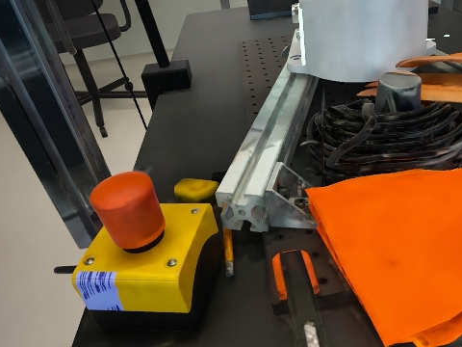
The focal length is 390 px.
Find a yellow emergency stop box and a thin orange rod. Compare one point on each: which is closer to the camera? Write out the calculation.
Yellow emergency stop box: at (160, 249), depth ≈ 25.7 cm
Thin orange rod: at (228, 251), depth ≈ 31.8 cm
Compare the depths: 25.7 < 31.8
Closer to the camera: yellow emergency stop box
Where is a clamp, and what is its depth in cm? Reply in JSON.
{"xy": [294, 268], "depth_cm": 26.0}
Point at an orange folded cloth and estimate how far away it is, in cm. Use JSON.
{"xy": [426, 288], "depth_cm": 25.7}
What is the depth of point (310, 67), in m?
0.463
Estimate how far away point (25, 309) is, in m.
1.176
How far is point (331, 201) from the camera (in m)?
0.304
